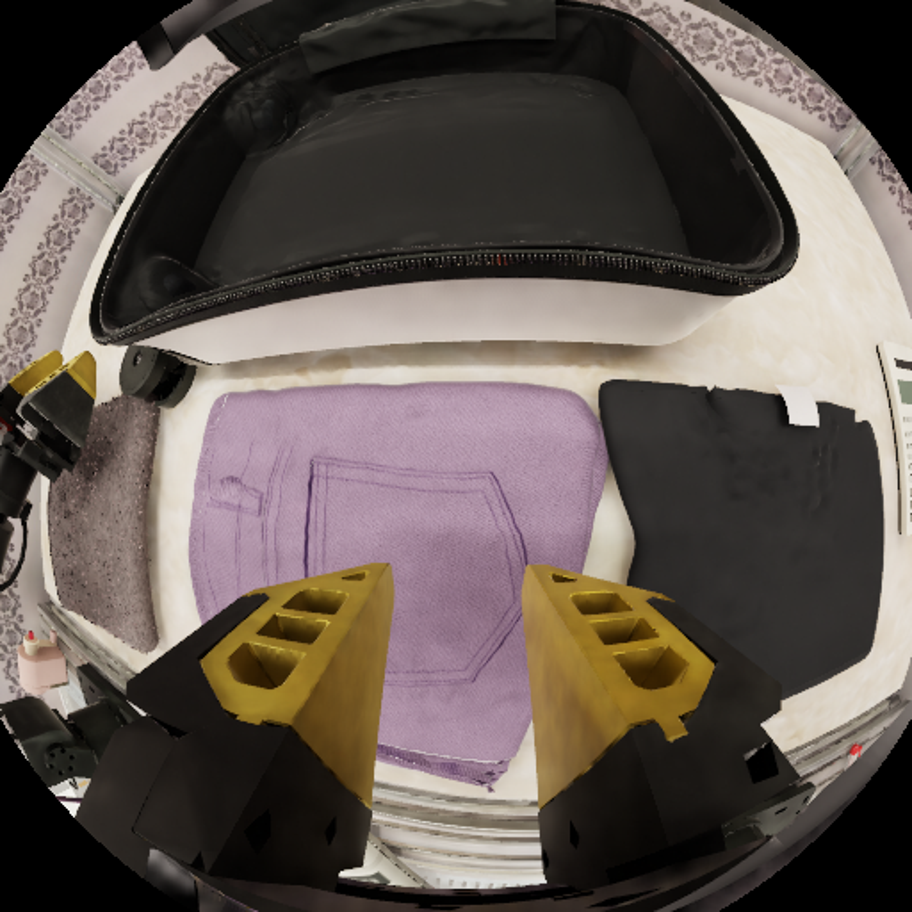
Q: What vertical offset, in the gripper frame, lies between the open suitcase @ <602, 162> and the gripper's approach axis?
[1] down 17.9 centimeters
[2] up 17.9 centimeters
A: [2]
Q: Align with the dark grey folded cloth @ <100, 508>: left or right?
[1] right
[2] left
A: [2]
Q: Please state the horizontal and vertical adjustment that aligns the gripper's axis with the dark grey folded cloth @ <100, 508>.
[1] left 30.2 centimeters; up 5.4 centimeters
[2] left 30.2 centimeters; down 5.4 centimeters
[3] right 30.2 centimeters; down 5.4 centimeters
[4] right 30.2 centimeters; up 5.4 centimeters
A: [2]
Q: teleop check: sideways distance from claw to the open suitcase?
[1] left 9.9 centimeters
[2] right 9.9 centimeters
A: [2]
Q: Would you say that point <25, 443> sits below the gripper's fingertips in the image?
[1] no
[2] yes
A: [1]
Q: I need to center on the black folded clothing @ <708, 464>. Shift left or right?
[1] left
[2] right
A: [2]
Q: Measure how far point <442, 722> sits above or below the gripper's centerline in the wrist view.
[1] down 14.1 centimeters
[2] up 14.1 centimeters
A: [1]
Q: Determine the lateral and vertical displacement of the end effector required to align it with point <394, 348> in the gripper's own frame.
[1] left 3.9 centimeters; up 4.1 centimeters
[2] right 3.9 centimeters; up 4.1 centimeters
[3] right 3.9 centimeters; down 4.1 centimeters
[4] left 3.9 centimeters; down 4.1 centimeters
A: [1]
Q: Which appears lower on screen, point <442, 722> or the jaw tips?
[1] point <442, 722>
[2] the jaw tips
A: [1]
